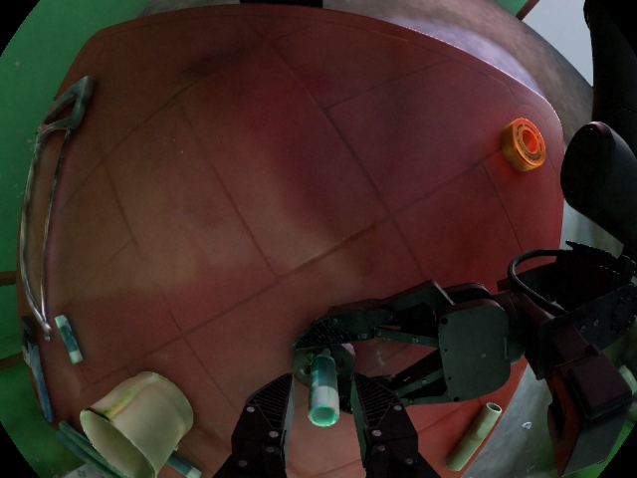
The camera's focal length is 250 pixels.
Moving straight along its axis, the tool tip reaches the level of the short pale green pipe @ (486, 416) after 0.041 metres.
The horizontal offset in the image from the tool tip to the short pale green pipe @ (486, 416) is 0.204 metres right.
To touch the large cylindrical container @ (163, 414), the robot must shift its gripper 0.156 metres left, 0.074 metres down and 0.019 metres forward.
To point right at the short pale green pipe @ (486, 416), the image-frame shift for the gripper is down.
The spot at pixel (268, 34) appears at a camera distance of 0.227 metres.
Lining up the fingers on the spot at pixel (284, 157) means moving them 0.029 metres left and 0.181 metres up.
The distance from the camera to the spot at pixel (284, 157) is 0.225 metres.
